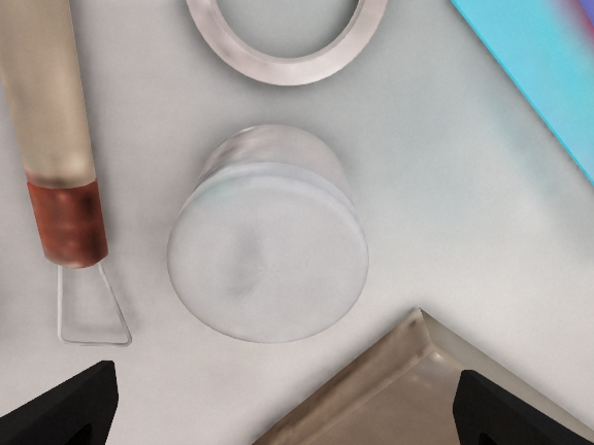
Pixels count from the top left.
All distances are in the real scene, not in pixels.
> Distance, the spot at pixel 561,44 to the spot at pixel 91,221?
Approximately 18.0cm
> Distance, the spot at pixel 444,401 to the spot at pixel 384,403?
Approximately 2.8cm
> Distance, the spot at pixel 396,371 to the spot at pixel 513,12?
Approximately 14.7cm
> How far is the spot at pixel 561,44 from where the picture was taken?
Approximately 14.4cm
> What's the depth of the spot at pixel 513,12 in this frame?
Approximately 13.9cm
> The spot at pixel 272,187 is how far from the camera?
Approximately 11.3cm
